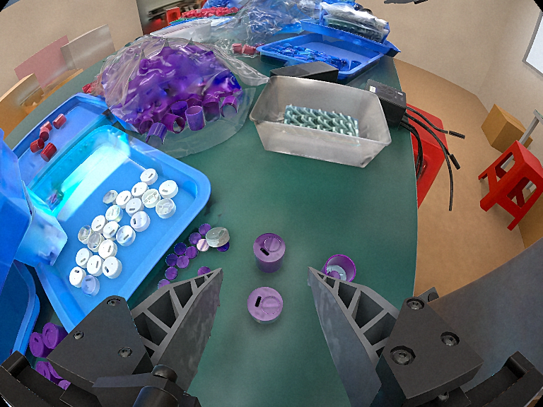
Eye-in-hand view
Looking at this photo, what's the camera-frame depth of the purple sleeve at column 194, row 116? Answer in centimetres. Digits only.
30.9
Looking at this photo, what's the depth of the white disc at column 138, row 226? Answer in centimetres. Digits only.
22.1
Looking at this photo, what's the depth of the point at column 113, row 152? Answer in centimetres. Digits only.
30.4
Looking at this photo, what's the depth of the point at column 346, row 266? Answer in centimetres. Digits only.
19.4
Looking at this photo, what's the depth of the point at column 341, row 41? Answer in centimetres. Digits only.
59.8
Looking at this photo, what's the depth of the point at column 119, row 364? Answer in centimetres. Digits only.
3.2
